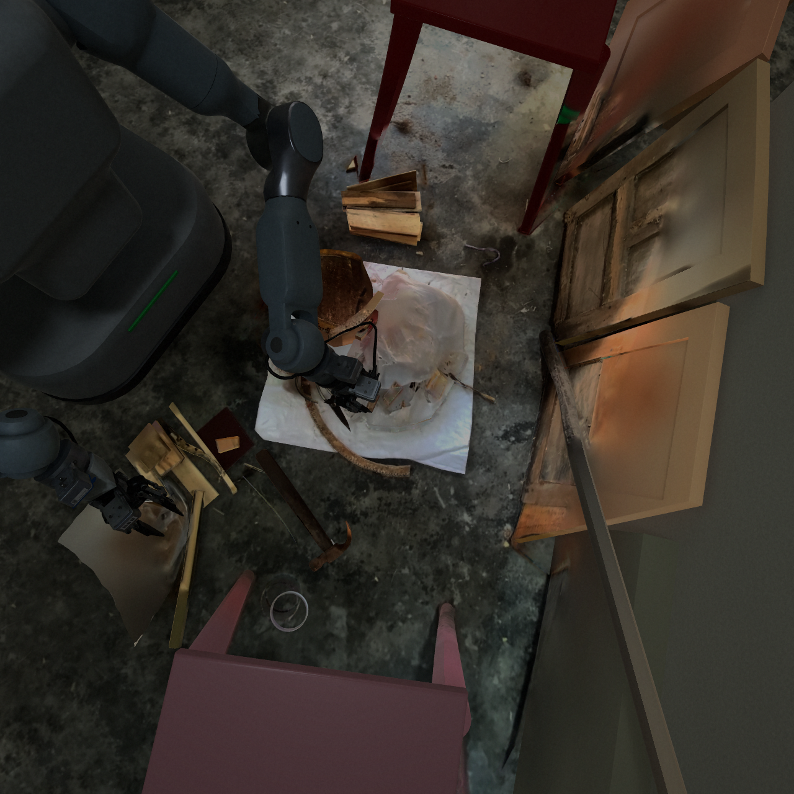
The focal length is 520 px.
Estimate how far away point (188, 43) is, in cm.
70.2
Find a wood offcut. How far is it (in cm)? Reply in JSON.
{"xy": [146, 441], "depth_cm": 119.3}
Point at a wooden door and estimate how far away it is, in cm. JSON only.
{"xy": [672, 221], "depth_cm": 99.6}
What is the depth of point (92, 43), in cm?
62.5
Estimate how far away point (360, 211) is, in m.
1.317
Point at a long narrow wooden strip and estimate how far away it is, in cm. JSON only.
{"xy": [191, 561], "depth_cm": 115.4}
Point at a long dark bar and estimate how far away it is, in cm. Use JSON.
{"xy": [591, 511], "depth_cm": 89.9}
